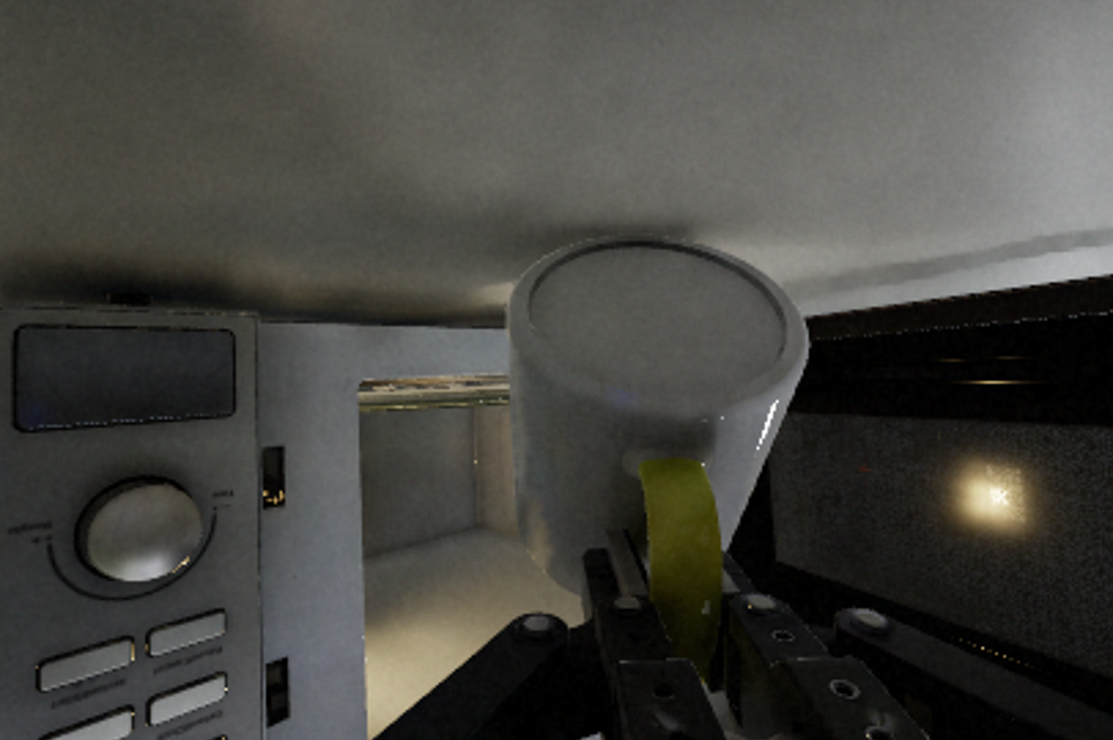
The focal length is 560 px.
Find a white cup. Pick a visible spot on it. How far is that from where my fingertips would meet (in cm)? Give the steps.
Where the fingertips would meet: at (649, 566), depth ≈ 15.5 cm
White cup: at (642, 379), depth ≈ 13.5 cm
Forward = object depth - fingertip depth = 13.5 - 15.5 = -2.0 cm
Right of the fingertips ≈ -0.5 cm
Down from the fingertips ≈ -5.3 cm
Distance = √(forward² + right² + down²) = √((-2.0)² + (-0.5)² + (-5.3)²) = 5.7 cm
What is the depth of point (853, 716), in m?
0.07
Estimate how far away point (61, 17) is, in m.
0.07
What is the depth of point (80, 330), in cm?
17.8
